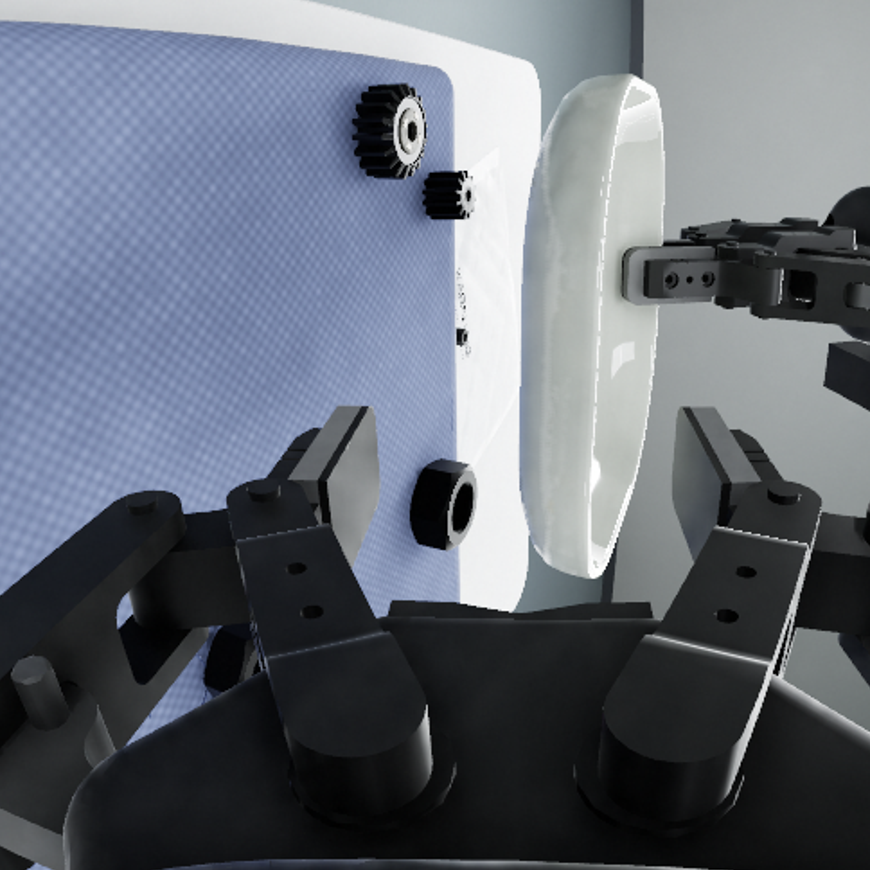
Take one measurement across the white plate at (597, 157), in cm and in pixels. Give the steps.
Physical size: about 12.7 cm
Edges: (573, 574), (602, 75)
Size in pixels = sqrt((602 - 573)^2 + (574 - 75)^2) = 500 px
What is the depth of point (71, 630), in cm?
7.9
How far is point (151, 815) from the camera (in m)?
0.053
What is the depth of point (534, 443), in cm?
18.1
